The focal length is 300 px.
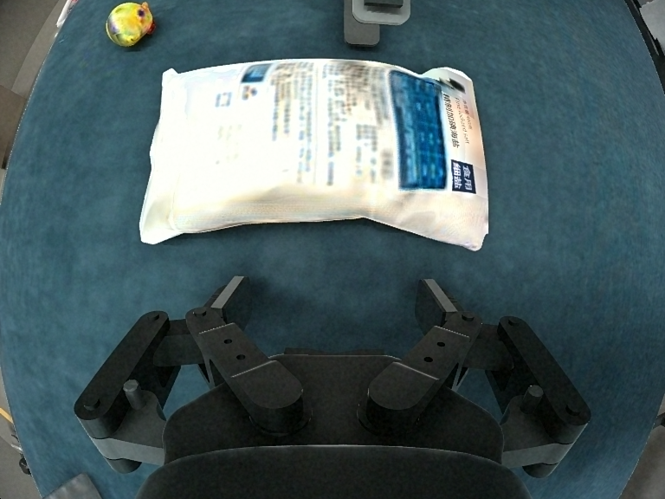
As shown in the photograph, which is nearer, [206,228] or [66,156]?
[206,228]

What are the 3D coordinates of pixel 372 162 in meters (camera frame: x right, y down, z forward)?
(0.017, -0.036, 0.120)

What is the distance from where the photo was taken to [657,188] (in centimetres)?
16.9

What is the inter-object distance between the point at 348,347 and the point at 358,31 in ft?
0.621

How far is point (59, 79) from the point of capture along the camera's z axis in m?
0.159

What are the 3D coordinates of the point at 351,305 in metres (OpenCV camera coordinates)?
(0.010, 0.030, 0.159)

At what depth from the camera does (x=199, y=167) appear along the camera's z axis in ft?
0.387

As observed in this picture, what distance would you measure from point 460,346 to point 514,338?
28 mm

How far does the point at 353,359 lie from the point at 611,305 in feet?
0.755

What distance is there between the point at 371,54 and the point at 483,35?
0.096 m

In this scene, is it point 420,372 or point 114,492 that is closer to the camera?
point 420,372

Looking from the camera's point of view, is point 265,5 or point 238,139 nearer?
point 238,139

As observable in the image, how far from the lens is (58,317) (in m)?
0.154

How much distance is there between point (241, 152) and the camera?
119 millimetres

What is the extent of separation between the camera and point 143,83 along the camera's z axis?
16.0 cm

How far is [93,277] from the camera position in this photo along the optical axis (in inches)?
6.14

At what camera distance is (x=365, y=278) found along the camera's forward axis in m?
0.160
